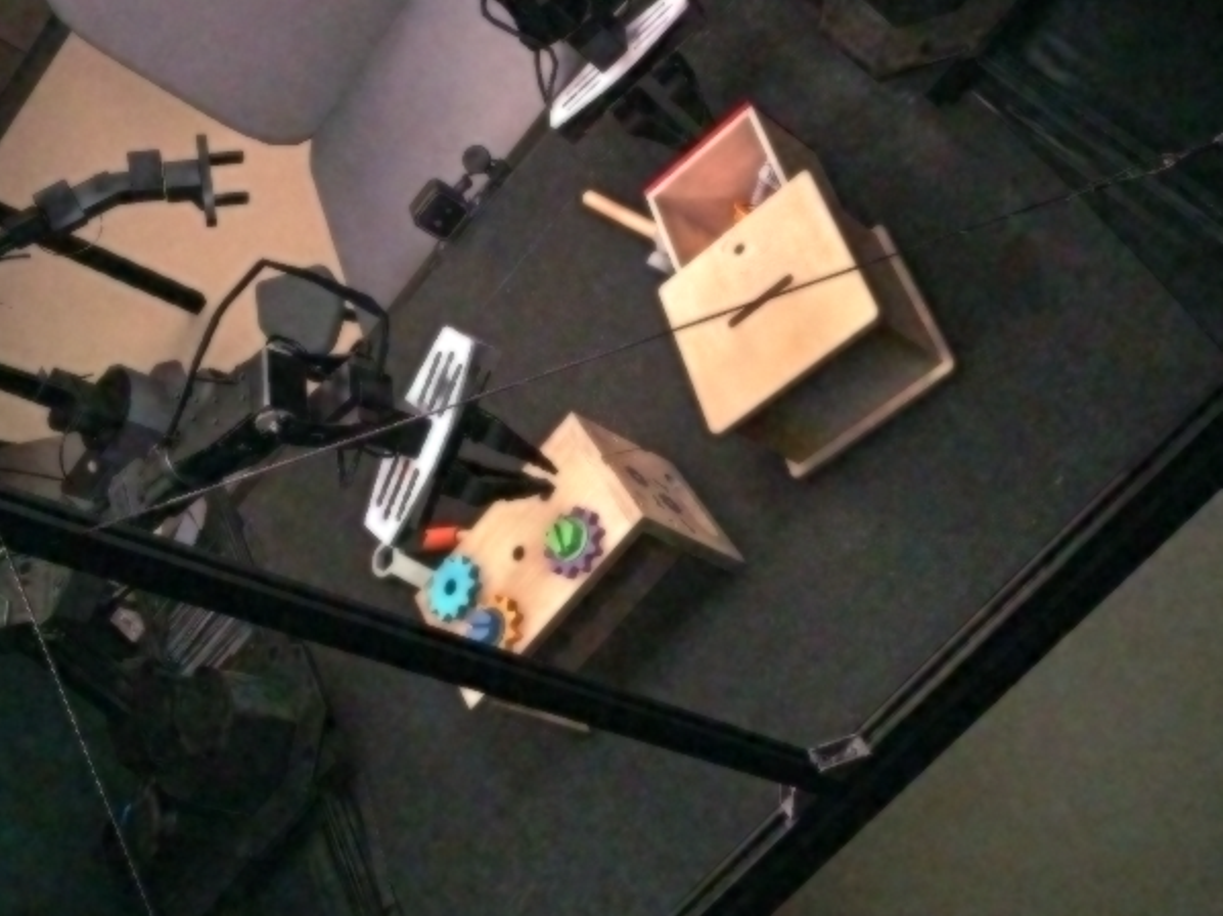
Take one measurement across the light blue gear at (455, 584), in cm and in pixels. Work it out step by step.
True size ≈ 5.4 cm
Edges: (444, 621), (465, 556)
Size in pixels = √((465 − 444)² + (621 − 556)²) = 68 px
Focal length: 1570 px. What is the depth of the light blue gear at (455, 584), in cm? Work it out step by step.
Distance = focal length × true size / size in pixels = 1570 × 5.4 / 68 = 124.7 cm
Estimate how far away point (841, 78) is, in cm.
129.6
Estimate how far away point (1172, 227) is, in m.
1.035
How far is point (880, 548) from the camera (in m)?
1.117
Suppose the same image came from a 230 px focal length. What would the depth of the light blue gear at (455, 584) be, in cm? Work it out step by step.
Distance = focal length × true size / size in pixels = 230 × 5.4 / 68 = 18.3 cm
